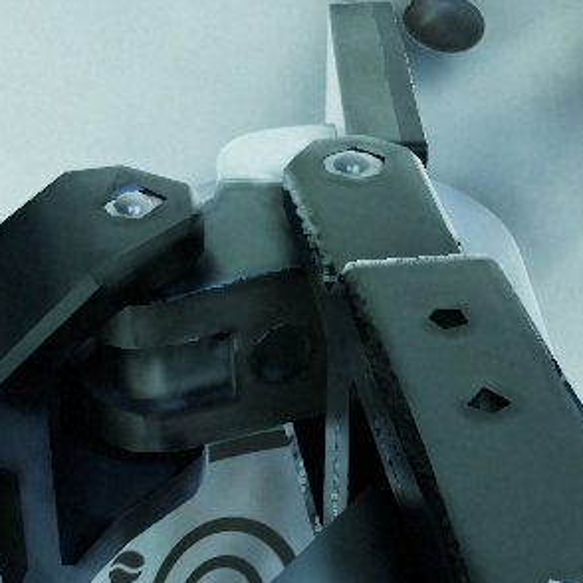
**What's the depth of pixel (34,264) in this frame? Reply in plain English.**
In camera coordinates, pixel (34,264) has a depth of 11.2 cm.

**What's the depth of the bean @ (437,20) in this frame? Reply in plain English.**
In camera coordinates, the bean @ (437,20) has a depth of 16.5 cm.

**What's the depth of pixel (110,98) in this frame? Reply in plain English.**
In camera coordinates, pixel (110,98) has a depth of 17.8 cm.

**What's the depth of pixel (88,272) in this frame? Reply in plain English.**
In camera coordinates, pixel (88,272) has a depth of 11.1 cm.

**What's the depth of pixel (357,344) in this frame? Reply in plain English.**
In camera coordinates, pixel (357,344) has a depth of 10.0 cm.

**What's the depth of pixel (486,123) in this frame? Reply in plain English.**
In camera coordinates, pixel (486,123) has a depth of 18.6 cm.

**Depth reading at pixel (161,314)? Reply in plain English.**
In camera coordinates, pixel (161,314) has a depth of 12.0 cm.

